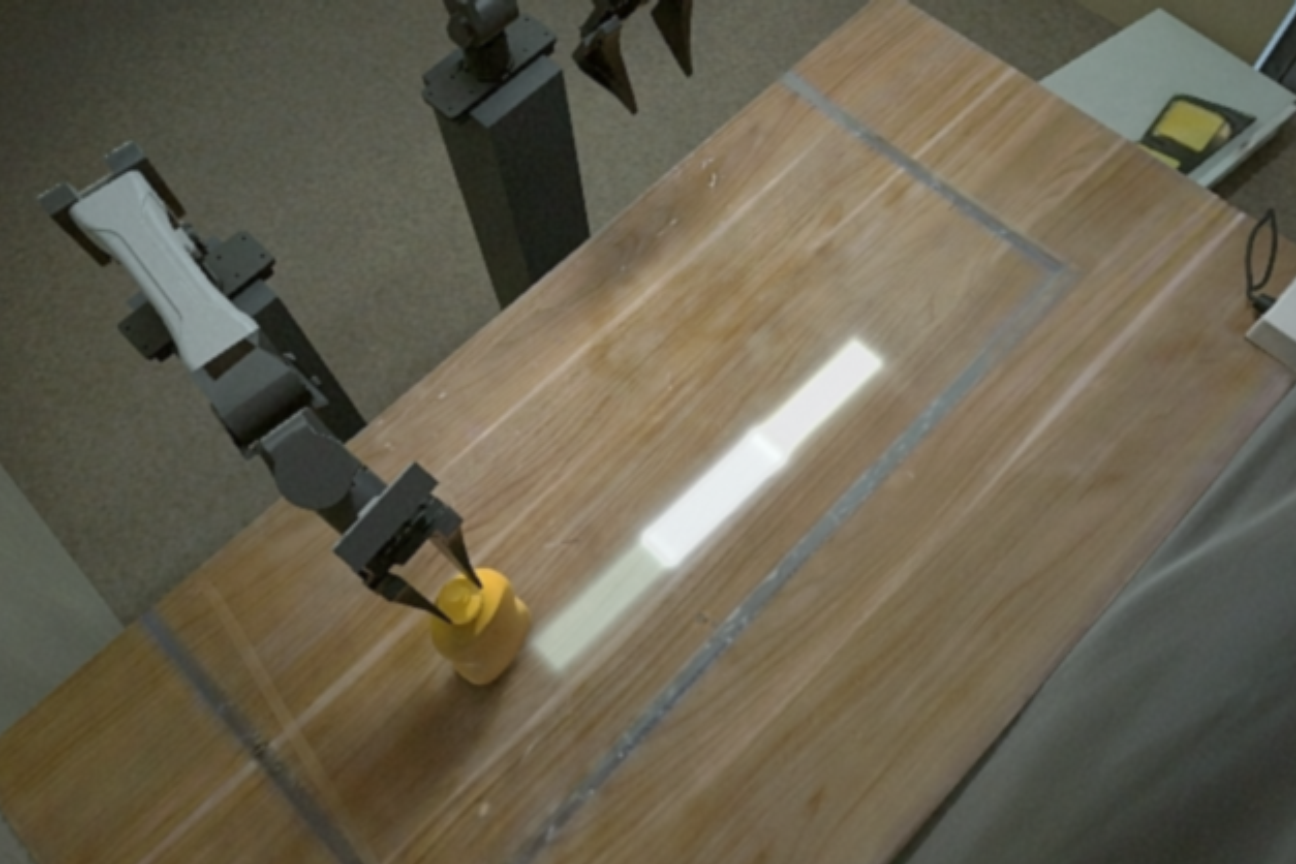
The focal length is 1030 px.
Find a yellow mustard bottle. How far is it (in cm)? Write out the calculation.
Location: (486, 639)
Endpoints: (449, 661), (514, 593)
Size in pixels = √((514 − 449)² + (661 − 593)²) = 94 px
Real size ≈ 8.9 cm
Distance from the camera = focal length × real size ÷ size in pixels = 1030 × 8.9 ÷ 94 = 97.5 cm
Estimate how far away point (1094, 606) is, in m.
1.071
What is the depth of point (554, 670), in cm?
107.7
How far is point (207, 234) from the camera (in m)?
2.426
